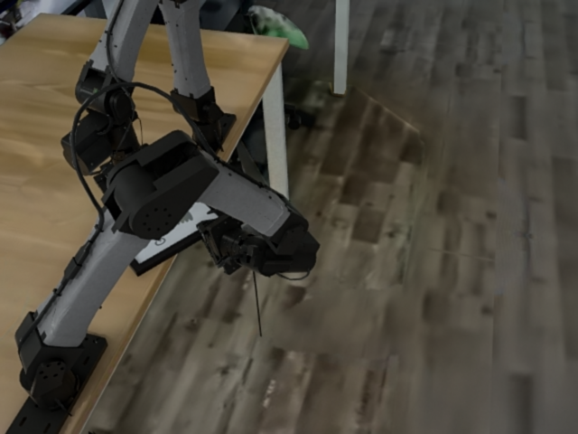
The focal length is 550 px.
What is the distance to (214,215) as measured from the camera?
42.02 inches

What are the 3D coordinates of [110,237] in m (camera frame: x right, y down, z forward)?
(-0.219, 0.025, 0.674)

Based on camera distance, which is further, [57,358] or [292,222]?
[292,222]

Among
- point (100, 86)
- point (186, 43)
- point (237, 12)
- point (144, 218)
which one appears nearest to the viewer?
point (144, 218)

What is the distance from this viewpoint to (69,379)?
80.6 cm

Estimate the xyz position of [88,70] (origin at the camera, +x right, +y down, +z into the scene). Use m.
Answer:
(-0.329, -0.241, 0.903)

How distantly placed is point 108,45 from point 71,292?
1.357ft

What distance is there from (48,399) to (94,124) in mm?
437

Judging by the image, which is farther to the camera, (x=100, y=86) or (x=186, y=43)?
(x=186, y=43)

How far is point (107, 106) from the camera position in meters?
0.896

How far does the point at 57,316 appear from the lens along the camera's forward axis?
71.1 centimetres

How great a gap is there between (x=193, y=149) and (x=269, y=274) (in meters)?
0.272

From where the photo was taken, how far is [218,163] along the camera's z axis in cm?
72.1

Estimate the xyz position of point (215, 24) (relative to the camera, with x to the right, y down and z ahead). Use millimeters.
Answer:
(-285, -744, 2131)

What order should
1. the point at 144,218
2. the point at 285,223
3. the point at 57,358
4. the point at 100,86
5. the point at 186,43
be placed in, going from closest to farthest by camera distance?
the point at 144,218, the point at 57,358, the point at 285,223, the point at 100,86, the point at 186,43

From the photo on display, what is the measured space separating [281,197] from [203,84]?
1.187ft

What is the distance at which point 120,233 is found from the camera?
26.37 inches

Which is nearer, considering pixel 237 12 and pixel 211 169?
pixel 211 169

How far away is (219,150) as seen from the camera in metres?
1.217

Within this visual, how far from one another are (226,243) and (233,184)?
22.4 centimetres

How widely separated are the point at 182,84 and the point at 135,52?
0.175 m

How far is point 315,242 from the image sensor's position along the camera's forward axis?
0.937 meters

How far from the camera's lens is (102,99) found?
885 mm
